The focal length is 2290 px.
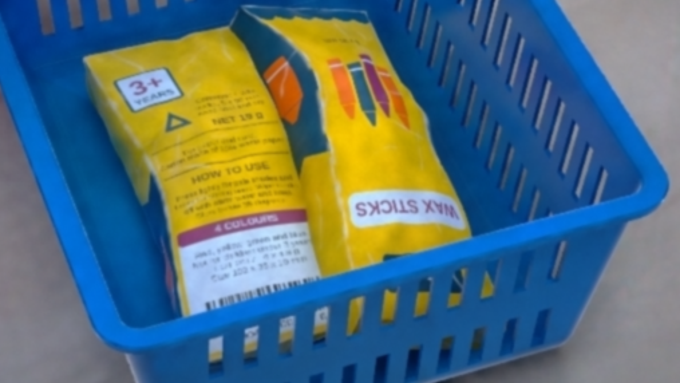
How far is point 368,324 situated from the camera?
44.6 cm

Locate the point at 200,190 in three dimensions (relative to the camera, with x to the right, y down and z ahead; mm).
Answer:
(-30, 0, 497)

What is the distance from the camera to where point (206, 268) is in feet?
1.589

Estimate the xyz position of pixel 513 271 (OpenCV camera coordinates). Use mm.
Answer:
(34, 16, 449)

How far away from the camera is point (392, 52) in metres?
0.550

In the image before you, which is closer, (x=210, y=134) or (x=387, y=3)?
(x=210, y=134)

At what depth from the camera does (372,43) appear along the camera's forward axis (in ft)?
1.747

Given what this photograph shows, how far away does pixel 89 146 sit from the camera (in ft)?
1.738

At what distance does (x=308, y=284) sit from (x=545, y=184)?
8.0cm

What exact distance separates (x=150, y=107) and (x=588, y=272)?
114 mm

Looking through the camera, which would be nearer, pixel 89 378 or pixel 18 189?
pixel 89 378

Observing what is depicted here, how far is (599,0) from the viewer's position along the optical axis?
22.30 inches

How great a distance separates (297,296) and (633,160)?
0.074m

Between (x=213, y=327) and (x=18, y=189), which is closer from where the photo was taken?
(x=213, y=327)

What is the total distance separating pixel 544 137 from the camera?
48.4 cm

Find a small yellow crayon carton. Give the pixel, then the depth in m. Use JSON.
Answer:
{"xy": [213, 245], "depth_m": 0.488}

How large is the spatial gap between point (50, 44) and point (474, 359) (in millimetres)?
139

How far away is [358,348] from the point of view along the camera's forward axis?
45.2cm
